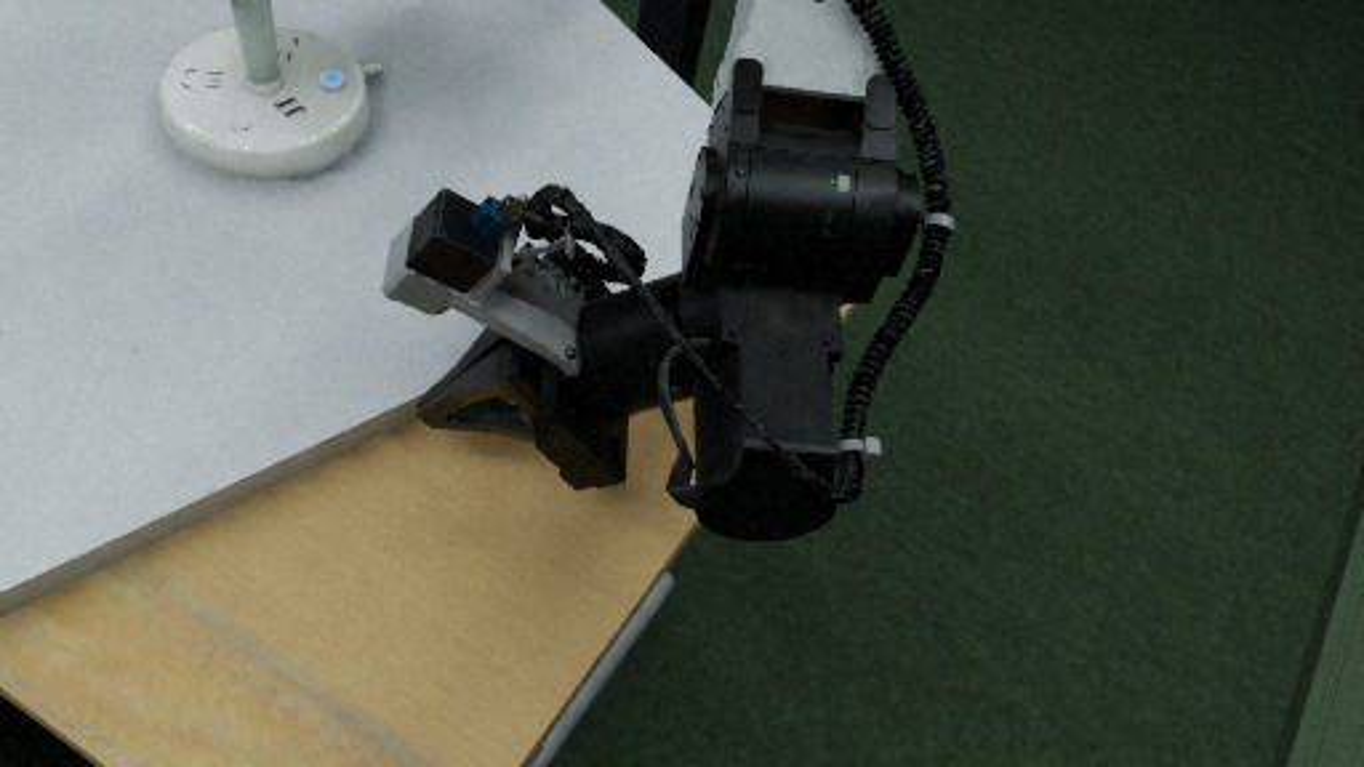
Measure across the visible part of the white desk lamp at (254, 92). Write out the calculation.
Physical size ≈ 11.9 cm
Endpoints: (180, 50), (351, 148)
Size in the image = √((351 - 180)² + (148 - 50)²) = 197 px
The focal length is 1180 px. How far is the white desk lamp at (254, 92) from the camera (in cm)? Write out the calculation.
Depth = focal length × physical size / size in the image = 1180 × 11.9 / 197 = 71.3 cm
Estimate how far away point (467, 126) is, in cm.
74.6
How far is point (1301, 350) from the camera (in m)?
1.61
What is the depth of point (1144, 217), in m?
1.72
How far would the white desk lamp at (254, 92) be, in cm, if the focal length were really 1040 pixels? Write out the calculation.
Depth = focal length × physical size / size in the image = 1040 × 11.9 / 197 = 62.8 cm
